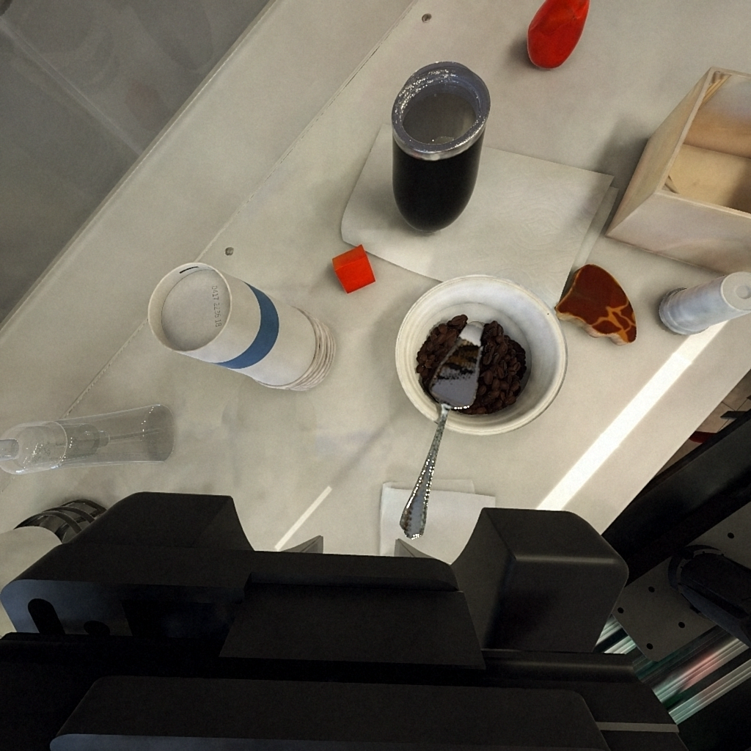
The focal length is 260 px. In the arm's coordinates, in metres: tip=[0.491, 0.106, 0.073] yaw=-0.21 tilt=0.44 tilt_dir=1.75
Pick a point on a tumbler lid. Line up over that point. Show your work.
Tumbler lid: pixel (434, 107)
Spot straight below the gripper: (388, 470)
Error right in the image ≈ 0.035 m
Error up in the image ≈ 0.332 m
Image right, in the arm's axes = (cos(yaw), sin(yaw)) = (cos(-0.21), sin(-0.21)) = (0.978, -0.208)
Image up, in the arm's axes = (-sin(yaw), cos(yaw)) = (0.208, 0.978)
Move = error right × image right + error up × image up = 0.035 × (0.978, -0.208) + 0.332 × (0.208, 0.978) = (0.103, 0.317) m
Target = tip + move = (0.491, 0.106) + (0.103, 0.317) = (0.594, 0.423) m
Length of the move = √(0.103² + 0.317²) = 0.333 m
Lined up to begin with (within 0.02 m)? 0.333 ≥ 0.02, so no
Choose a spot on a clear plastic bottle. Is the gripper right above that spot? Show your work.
Clear plastic bottle: pixel (155, 436)
Spot straight below the gripper: (388, 470)
Error right in the image ≈ -0.289 m
Error up in the image ≈ 0.021 m
Image right, in the arm's axes = (cos(yaw), sin(yaw)) = (cos(-0.21), sin(-0.21)) = (0.978, -0.208)
Image up, in the arm's axes = (-sin(yaw), cos(yaw)) = (0.208, 0.978)
Move = error right × image right + error up × image up = -0.289 × (0.978, -0.208) + 0.021 × (0.208, 0.978) = (-0.278, 0.081) m
Target = tip + move = (0.491, 0.106) + (-0.278, 0.081) = (0.213, 0.187) m
Length of the move = √((-0.278)² + 0.081²) = 0.290 m
Lined up (within 0.02 m)? 0.290 ≥ 0.02, so no
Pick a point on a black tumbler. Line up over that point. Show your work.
Black tumbler: pixel (428, 188)
Spot straight below the gripper: (388, 470)
Error right in the image ≈ 0.033 m
Error up in the image ≈ 0.281 m
Image right, in the arm's axes = (cos(yaw), sin(yaw)) = (cos(-0.21), sin(-0.21)) = (0.978, -0.208)
Image up, in the arm's axes = (-sin(yaw), cos(yaw)) = (0.208, 0.978)
Move = error right × image right + error up × image up = 0.033 × (0.978, -0.208) + 0.281 × (0.208, 0.978) = (0.091, 0.268) m
Target = tip + move = (0.491, 0.106) + (0.091, 0.268) = (0.582, 0.374) m
Length of the move = √(0.091² + 0.268²) = 0.283 m
Lined up to begin with (within 0.02 m)? 0.283 ≥ 0.02, so no
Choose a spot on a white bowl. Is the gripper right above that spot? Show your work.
White bowl: pixel (517, 312)
Spot straight below the gripper: (388, 470)
Error right in the image ≈ 0.127 m
Error up in the image ≈ 0.177 m
Image right, in the arm's axes = (cos(yaw), sin(yaw)) = (cos(-0.21), sin(-0.21)) = (0.978, -0.208)
Image up, in the arm's axes = (-sin(yaw), cos(yaw)) = (0.208, 0.978)
Move = error right × image right + error up × image up = 0.127 × (0.978, -0.208) + 0.177 × (0.208, 0.978) = (0.161, 0.147) m
Target = tip + move = (0.491, 0.106) + (0.161, 0.147) = (0.652, 0.253) m
Length of the move = √(0.161² + 0.147²) = 0.218 m
Lined up (within 0.02 m)? 0.218 ≥ 0.02, so no
